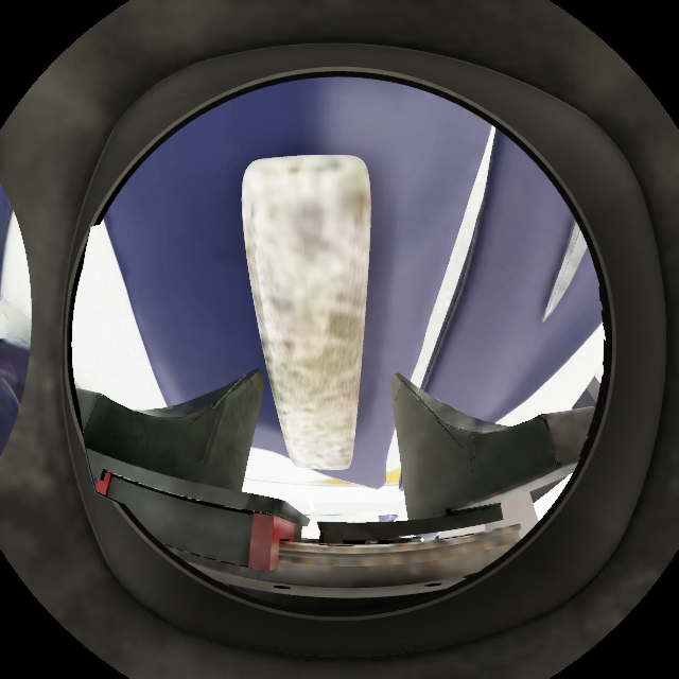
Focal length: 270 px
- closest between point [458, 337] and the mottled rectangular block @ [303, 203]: The mottled rectangular block @ [303, 203].
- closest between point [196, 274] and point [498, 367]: Point [196, 274].
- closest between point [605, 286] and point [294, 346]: Point [605, 286].
